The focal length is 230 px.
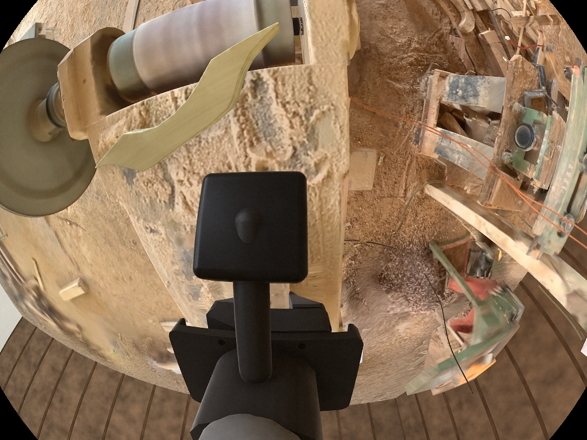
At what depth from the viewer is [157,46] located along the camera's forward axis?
122 millimetres

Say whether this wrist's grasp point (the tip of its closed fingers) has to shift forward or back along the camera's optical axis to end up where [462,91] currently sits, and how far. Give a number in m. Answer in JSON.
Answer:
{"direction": "forward", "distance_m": 0.416}

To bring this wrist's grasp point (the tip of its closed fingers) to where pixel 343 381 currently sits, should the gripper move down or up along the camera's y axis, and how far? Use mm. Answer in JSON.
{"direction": "down", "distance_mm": 19}

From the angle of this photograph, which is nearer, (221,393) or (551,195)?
(221,393)

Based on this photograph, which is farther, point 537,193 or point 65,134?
point 537,193

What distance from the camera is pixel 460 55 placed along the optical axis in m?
0.771

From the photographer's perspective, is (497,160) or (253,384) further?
(497,160)

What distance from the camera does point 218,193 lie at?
83 millimetres

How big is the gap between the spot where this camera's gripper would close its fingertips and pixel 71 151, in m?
0.361

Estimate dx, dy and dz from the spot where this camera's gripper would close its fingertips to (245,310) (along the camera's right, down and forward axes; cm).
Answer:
(-0.1, -3.9, -12.9)

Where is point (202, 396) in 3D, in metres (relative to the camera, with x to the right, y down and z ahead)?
(-0.058, 0.112, 0.110)

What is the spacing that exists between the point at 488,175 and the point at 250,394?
0.716 metres

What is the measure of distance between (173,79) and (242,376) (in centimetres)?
21.0

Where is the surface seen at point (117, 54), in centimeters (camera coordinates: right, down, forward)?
(-14.9, -14.1, 12.0)

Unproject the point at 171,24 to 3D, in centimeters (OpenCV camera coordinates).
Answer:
(-9.4, -15.0, 11.6)

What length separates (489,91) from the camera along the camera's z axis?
0.484m

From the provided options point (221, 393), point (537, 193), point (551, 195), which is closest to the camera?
point (221, 393)

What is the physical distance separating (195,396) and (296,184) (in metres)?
0.144

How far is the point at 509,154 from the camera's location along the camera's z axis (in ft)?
1.369

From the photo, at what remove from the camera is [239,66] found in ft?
0.401

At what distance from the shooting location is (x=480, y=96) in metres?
0.535

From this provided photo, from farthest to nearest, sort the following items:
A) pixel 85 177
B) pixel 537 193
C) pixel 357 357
pixel 537 193
pixel 85 177
pixel 357 357

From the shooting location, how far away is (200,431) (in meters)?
0.059

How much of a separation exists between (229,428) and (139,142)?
0.598ft

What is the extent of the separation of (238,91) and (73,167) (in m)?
0.304

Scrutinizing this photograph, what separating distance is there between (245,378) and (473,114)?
131.9cm

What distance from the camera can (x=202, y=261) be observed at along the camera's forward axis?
2.98 inches
